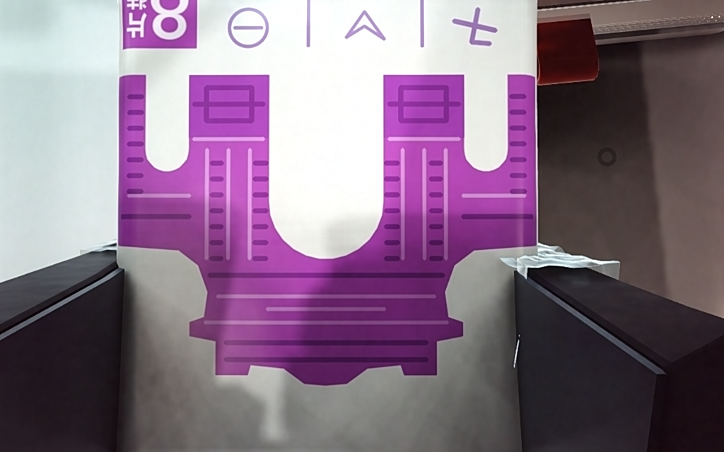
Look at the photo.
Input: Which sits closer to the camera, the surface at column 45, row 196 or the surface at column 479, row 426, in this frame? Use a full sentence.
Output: Comparing the surface at column 45, row 196 with the surface at column 479, row 426, the nearer to the camera is the surface at column 479, row 426.
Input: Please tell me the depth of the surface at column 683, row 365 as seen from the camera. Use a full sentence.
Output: In this image, the depth of the surface at column 683, row 365 is roughly 6.4 centimetres.
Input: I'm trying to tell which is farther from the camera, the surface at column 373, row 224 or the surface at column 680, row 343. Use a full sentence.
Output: Depth comparison of the surface at column 373, row 224 and the surface at column 680, row 343: the farther is the surface at column 373, row 224.
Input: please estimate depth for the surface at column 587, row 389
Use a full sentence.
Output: The camera sees the surface at column 587, row 389 at a depth of 8.1 centimetres.
